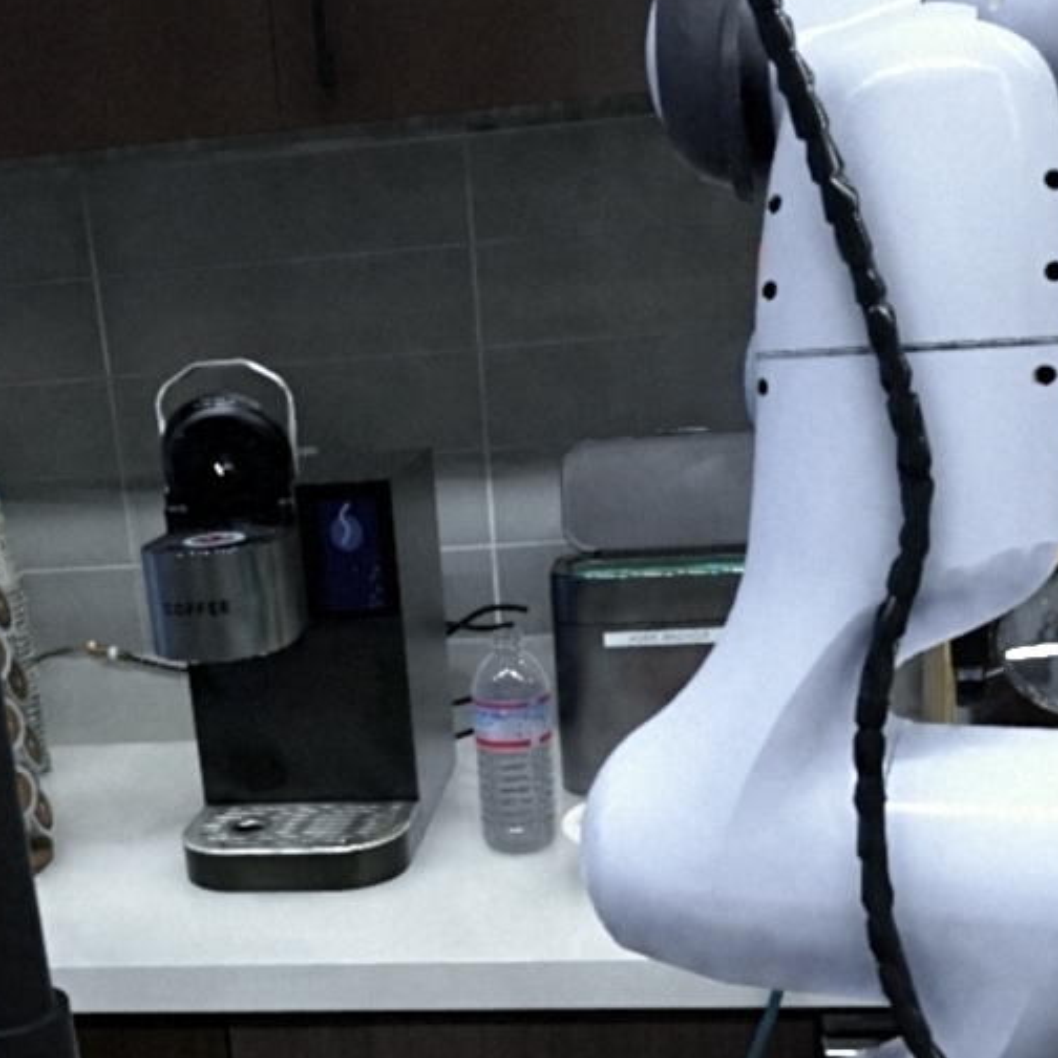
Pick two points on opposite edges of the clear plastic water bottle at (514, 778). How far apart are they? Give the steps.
Real size ≈ 18.1 cm
Edge pixels: (508, 646), (519, 854)
Size in pixels = √((519 − 508)² + (854 − 646)²) = 208 px
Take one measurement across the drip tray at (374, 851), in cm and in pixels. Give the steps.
Real size ≈ 20.5 cm
Edge pixels: (182, 850), (419, 845)
Size in pixels = √((419 − 182)² + (850 − 845)²) = 237 px
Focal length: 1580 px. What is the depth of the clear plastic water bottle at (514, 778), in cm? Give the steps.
Distance = focal length × real size ÷ size in pixels = 1580 × 18.1 ÷ 208 = 137.5 cm
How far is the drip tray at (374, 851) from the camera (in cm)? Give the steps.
Distance = focal length × real size ÷ size in pixels = 1580 × 20.5 ÷ 237 = 136.7 cm
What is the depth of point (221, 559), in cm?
126.1
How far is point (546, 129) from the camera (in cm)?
157.2
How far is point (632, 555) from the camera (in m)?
1.54
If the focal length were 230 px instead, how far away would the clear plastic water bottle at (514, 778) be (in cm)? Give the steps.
Distance = focal length × real size ÷ size in pixels = 230 × 18.1 ÷ 208 = 20.0 cm
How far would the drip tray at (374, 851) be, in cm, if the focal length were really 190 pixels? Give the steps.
Distance = focal length × real size ÷ size in pixels = 190 × 20.5 ÷ 237 = 16.4 cm
